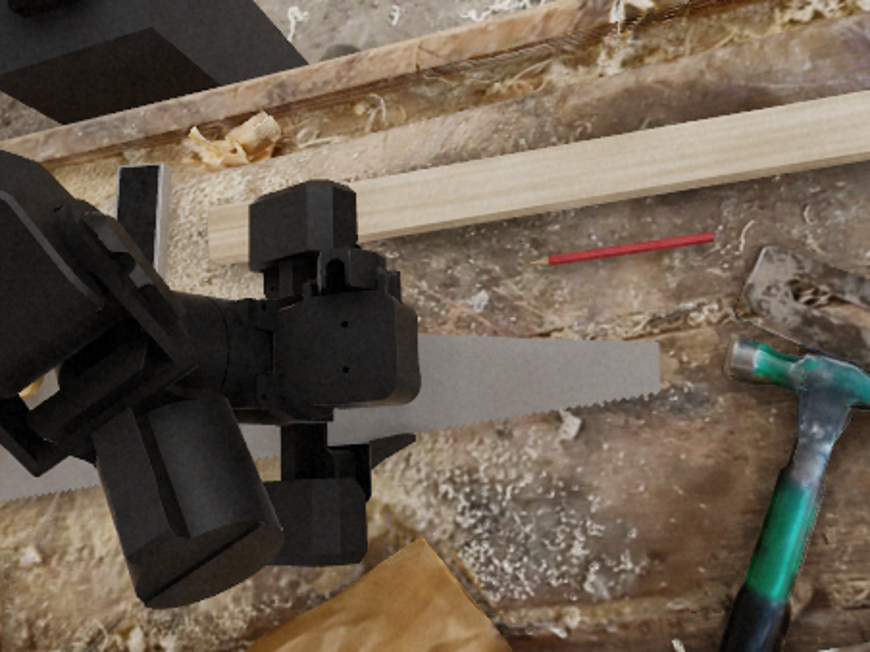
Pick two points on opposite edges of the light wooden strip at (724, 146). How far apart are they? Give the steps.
True size ~ 3.7 cm
Edge pixels: (720, 117), (731, 182)
Size in the image = sqrt((731 - 720)**2 + (182 - 117)**2) = 66 px
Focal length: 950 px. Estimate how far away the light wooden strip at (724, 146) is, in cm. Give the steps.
Distance = focal length * true size / size in the image = 950 * 3.7 / 66 = 53.3 cm
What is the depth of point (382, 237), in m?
0.587
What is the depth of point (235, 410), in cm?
42.4
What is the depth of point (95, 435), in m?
0.351
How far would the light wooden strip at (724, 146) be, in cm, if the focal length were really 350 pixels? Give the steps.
Distance = focal length * true size / size in the image = 350 * 3.7 / 66 = 19.6 cm
